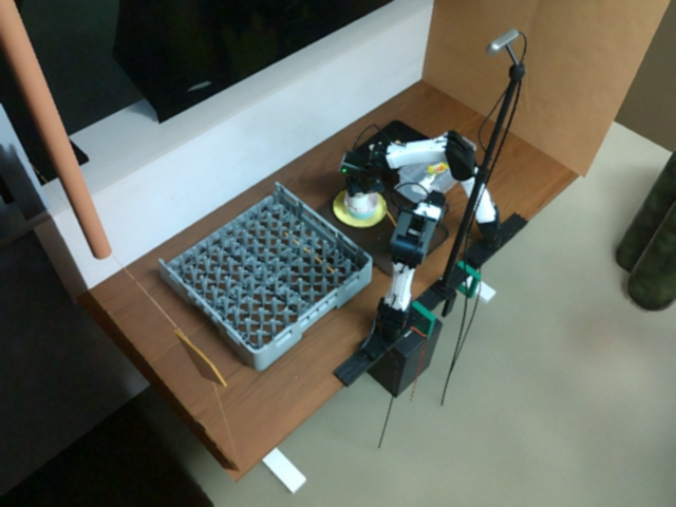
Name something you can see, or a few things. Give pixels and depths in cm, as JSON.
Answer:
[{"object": "grey dishwasher rack", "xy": [229, 336], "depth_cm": 181.4}]

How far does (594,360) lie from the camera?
2.739m

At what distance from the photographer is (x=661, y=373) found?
2713 millimetres

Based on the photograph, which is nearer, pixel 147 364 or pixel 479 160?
pixel 147 364

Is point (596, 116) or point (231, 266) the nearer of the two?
point (231, 266)

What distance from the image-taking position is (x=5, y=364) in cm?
190.6

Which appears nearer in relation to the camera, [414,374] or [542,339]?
[414,374]

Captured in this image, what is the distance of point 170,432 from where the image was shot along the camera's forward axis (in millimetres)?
2469

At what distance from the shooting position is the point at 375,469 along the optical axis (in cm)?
241.0

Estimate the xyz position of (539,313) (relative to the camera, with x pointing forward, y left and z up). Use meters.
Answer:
(2.881, -0.930, -0.276)

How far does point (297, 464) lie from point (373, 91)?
4.893 feet

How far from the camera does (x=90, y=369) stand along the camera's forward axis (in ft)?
7.310

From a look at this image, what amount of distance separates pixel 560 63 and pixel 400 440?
1.532m

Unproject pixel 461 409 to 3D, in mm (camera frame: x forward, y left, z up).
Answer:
(2576, -508, -643)

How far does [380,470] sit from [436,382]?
17.79 inches

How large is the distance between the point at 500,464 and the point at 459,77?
1.549m

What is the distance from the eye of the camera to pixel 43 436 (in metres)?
2.268

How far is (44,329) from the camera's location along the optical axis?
1.936 meters
